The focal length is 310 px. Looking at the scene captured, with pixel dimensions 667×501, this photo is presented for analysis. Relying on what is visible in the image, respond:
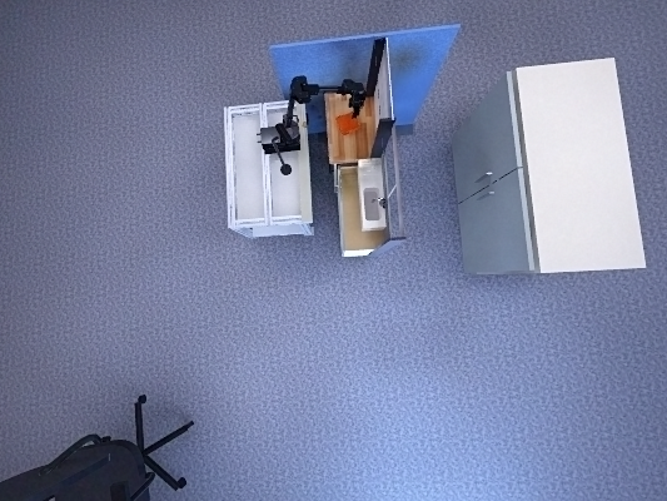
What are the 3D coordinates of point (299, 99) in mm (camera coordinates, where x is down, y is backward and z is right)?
(-599, -1238, -139)

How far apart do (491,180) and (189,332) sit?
2033 mm

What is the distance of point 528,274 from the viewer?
82.11 inches

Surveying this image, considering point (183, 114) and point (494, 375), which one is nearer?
point (494, 375)

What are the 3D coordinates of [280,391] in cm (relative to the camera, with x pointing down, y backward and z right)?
(92.2, -202.6, -35.0)

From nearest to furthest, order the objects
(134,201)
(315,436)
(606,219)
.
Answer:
(606,219)
(315,436)
(134,201)

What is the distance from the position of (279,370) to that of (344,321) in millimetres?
536

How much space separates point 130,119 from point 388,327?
236.5 cm

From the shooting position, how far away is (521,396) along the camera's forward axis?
202.1 cm

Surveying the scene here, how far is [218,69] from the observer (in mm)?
2227

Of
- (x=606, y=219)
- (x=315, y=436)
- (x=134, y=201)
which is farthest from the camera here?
(x=134, y=201)

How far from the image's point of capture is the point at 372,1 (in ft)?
7.42

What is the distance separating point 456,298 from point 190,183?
1.96 meters

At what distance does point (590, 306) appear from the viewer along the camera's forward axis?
6.782 ft

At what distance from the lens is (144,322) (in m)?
2.07

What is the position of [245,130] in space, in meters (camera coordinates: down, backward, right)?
(-0.652, -1.674, -0.483)

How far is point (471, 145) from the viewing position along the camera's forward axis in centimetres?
184.4

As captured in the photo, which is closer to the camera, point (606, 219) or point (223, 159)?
point (606, 219)

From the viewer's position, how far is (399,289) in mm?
2081

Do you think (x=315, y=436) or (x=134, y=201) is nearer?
(x=315, y=436)

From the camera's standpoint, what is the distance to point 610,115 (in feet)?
4.68

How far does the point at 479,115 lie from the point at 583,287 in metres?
1.27

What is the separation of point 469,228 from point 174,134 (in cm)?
209.8
